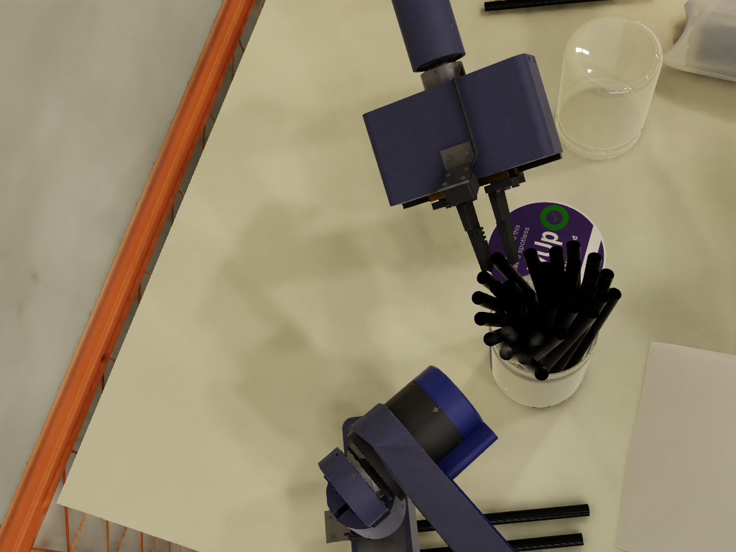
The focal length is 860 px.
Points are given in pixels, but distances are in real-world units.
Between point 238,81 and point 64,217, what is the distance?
0.959ft

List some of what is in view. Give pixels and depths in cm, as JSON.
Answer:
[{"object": "black straw", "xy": [536, 514], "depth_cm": 80.8}, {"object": "clear jar", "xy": [613, 51], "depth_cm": 84.3}]

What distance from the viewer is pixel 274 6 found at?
1.082 m

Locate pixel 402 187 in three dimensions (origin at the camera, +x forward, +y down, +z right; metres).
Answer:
(0.737, -0.076, 0.030)

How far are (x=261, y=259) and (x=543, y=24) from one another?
0.433m

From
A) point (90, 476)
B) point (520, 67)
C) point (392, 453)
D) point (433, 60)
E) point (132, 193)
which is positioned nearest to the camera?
point (392, 453)

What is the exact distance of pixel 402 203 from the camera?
2.478 feet

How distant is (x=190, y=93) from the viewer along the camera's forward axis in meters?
1.044

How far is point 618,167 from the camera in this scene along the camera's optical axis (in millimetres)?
939

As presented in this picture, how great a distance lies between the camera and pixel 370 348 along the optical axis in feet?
2.964

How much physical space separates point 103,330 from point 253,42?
0.397 metres

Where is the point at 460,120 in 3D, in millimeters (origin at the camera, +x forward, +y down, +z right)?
(706, -127, 76)

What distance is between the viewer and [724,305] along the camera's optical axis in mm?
869

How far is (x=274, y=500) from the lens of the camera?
0.860 m

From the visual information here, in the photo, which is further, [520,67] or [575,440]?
[575,440]

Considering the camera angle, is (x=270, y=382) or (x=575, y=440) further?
(x=270, y=382)

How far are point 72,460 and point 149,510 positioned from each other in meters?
0.172

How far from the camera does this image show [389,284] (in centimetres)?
92.7
